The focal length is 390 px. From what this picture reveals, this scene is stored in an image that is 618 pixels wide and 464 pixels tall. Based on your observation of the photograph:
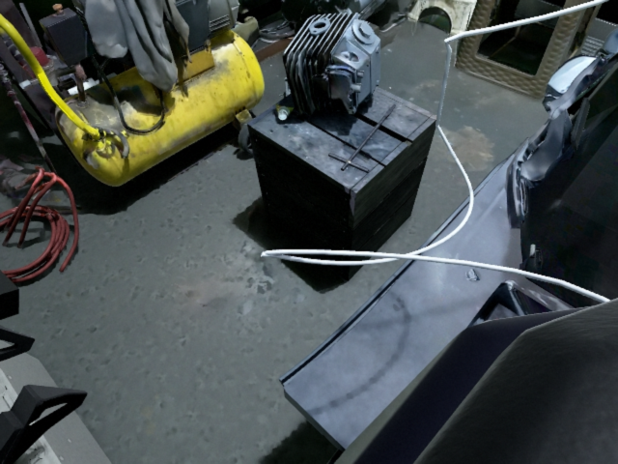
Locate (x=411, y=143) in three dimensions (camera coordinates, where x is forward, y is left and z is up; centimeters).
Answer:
(77.0, -20.1, 17.3)

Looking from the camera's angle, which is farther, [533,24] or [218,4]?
[533,24]

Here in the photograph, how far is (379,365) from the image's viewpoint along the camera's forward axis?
1.746ft

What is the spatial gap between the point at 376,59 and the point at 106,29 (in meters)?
0.551

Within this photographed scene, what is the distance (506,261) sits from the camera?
0.568 meters

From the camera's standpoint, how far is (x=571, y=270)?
1.707ft

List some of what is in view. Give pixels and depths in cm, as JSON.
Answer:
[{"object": "gray cloth rag", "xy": [134, 26], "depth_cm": 81.9}, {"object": "white cable", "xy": [399, 256], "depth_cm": 29.8}]

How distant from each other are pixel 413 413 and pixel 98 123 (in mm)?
1000

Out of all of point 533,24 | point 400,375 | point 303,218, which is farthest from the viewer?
point 533,24

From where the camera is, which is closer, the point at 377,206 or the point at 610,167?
the point at 610,167

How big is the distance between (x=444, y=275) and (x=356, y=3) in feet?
3.843

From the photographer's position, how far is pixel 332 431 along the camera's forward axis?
19.33 inches

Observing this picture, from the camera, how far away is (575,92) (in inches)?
23.93

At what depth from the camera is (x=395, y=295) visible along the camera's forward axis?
57.5 cm

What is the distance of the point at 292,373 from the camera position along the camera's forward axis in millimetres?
539

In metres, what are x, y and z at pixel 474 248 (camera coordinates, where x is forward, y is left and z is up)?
(0.585, -0.246, -0.025)

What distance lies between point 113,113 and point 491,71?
1220mm

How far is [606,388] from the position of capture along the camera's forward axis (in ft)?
0.284
